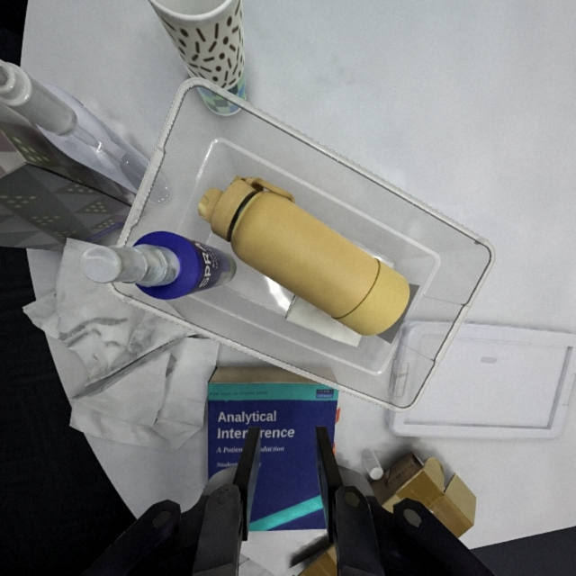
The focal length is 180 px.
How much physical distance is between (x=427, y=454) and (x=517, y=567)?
1468 mm

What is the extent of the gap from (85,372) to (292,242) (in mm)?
369

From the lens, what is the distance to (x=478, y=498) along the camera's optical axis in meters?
0.357

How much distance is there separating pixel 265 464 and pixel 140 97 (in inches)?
21.29

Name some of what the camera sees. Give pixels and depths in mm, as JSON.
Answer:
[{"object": "small translucent cylinder", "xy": [367, 460], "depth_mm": 310}, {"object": "white crumpled tissues", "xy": [175, 404], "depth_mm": 279}, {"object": "clear pump bottle", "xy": [121, 166], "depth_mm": 181}, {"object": "yellow cylinder", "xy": [328, 270], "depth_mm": 193}, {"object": "blue bottle", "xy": [200, 265], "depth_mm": 141}]

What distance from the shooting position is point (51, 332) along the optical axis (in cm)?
25.0

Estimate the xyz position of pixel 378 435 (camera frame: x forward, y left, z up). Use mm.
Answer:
(327, -160, -261)

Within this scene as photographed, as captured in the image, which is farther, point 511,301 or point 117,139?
point 511,301

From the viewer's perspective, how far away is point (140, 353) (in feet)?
0.839

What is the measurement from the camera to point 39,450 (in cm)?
100.8

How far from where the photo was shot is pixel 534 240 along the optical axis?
0.310m

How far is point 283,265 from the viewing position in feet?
0.644

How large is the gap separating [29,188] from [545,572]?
7.057ft

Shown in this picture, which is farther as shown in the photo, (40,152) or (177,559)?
(40,152)

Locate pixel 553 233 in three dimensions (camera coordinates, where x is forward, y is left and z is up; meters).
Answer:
(0.311, -0.447, 0.092)

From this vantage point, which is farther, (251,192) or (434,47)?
(434,47)

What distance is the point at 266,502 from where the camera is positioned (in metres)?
0.276

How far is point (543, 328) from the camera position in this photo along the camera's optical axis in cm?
32.9
